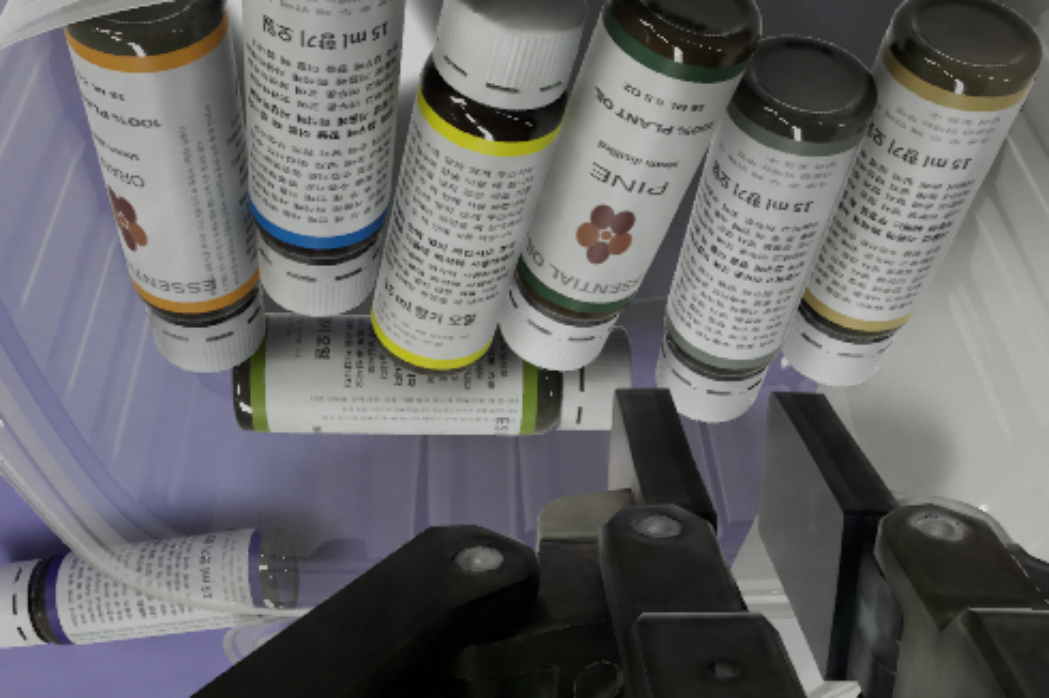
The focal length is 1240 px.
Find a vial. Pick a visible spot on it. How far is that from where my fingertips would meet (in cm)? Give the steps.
Where the fingertips would meet: pixel (713, 456), depth: about 17.1 cm
Vial: pixel (508, 67), depth: about 18.1 cm
Forward = object depth - fingertip depth = 18.1 - 17.1 = 1.0 cm
Right of the fingertips: about -2.8 cm
Down from the fingertips: about -5.6 cm
Total distance = sqrt(forward^2 + right^2 + down^2) = sqrt(1.0^2 + (-2.8)^2 + (-5.6)^2) = 6.3 cm
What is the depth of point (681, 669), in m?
0.095
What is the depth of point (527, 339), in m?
0.232
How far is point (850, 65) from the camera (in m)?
0.201
